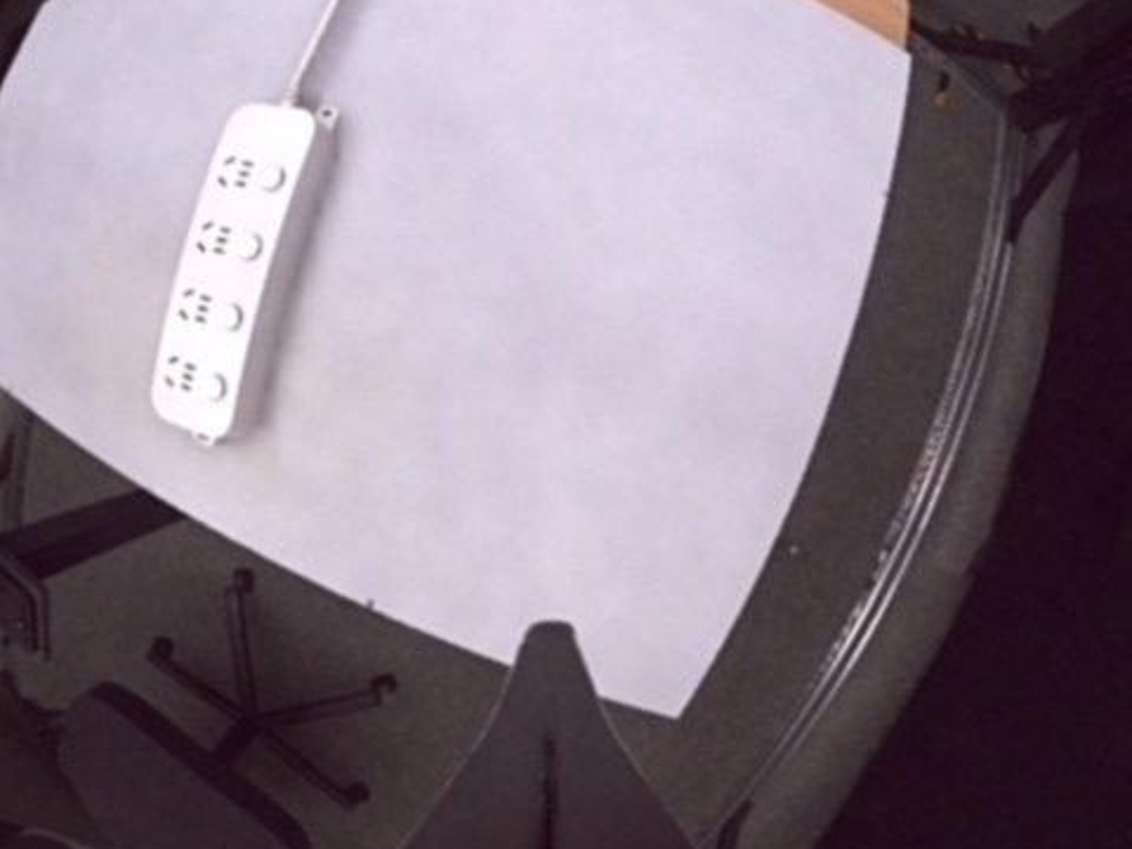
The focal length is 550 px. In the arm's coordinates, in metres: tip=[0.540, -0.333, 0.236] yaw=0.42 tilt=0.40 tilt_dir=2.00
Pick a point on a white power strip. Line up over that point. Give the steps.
White power strip: pixel (272, 156)
Where the gripper would land: (552, 456)
Gap right in the image: about -0.152 m
Gap up in the image: about 0.184 m
Image right, in the arm's axes = (cos(yaw), sin(yaw)) = (cos(0.42), sin(0.42)) = (0.913, 0.408)
Image up, in the arm's axes = (-sin(yaw), cos(yaw)) = (-0.408, 0.913)
Move = gap right * image right + gap up * image up = -0.152 * (0.913, 0.408) + 0.184 * (-0.408, 0.913) = (-0.214, 0.106) m
Target = tip + move = (0.540, -0.333) + (-0.214, 0.106) = (0.326, -0.227) m
Distance to move = sqrt((-0.214)^2 + 0.106^2) = 0.239 m
Lined up to begin with (within 0.02 m)? 0.239 >= 0.02, so no
